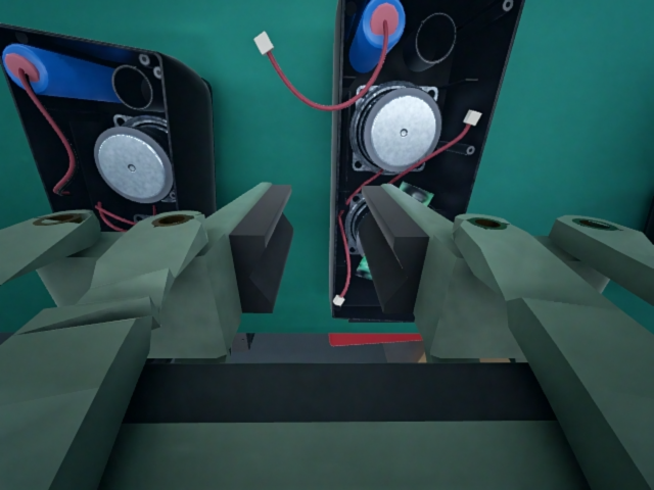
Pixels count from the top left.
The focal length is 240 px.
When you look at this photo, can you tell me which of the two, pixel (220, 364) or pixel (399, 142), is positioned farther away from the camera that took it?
pixel (399, 142)
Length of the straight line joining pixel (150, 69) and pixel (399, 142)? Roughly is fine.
19 centimetres
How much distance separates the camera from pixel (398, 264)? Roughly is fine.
6 centimetres
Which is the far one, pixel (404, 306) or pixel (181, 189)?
pixel (181, 189)
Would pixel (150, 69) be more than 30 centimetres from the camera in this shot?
no
